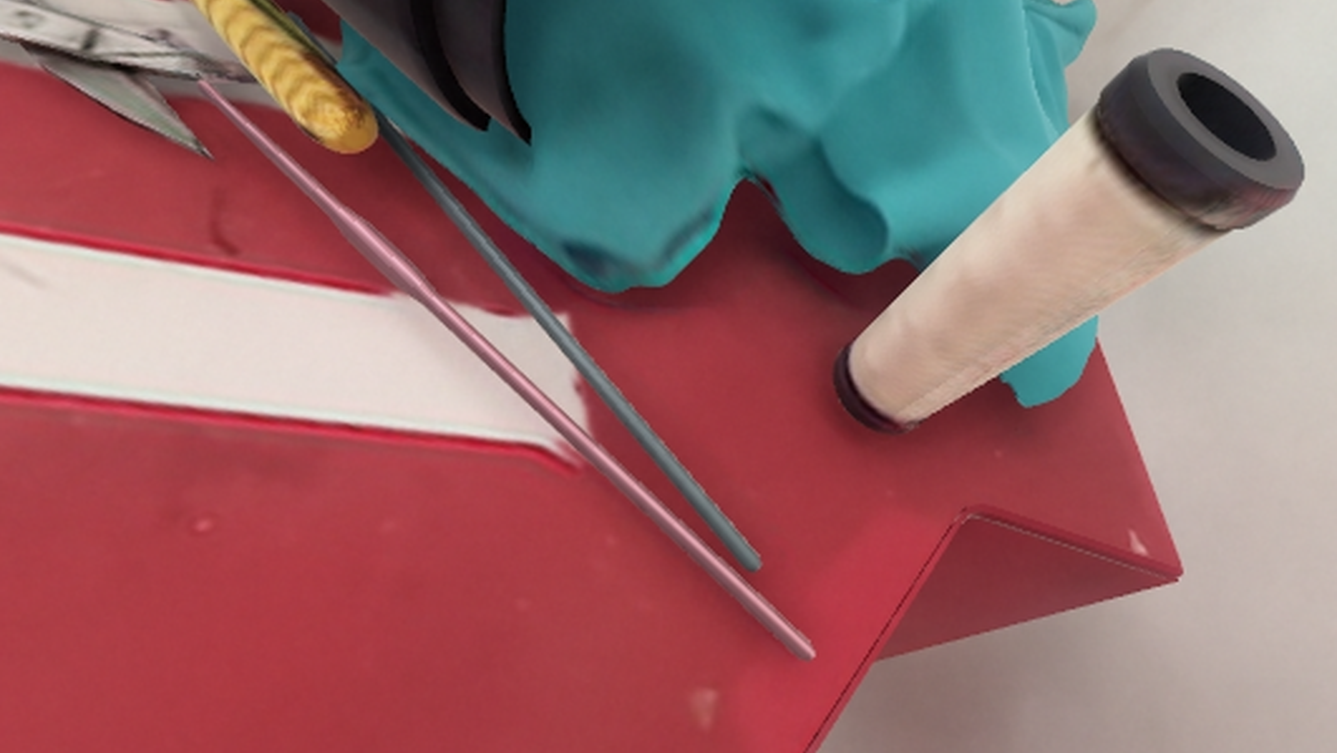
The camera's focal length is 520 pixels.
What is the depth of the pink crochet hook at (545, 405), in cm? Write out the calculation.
Actual size ≈ 13.2 cm
Opposite edges: (196, 82), (815, 654)
Size in pixels = √((815 - 196)² + (654 - 82)²) = 843 px
Distance = focal length × actual size / size in pixels = 520 × 13.2 / 843 = 8.1 cm
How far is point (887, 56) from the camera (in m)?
0.089
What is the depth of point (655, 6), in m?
0.072
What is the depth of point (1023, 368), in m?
0.097
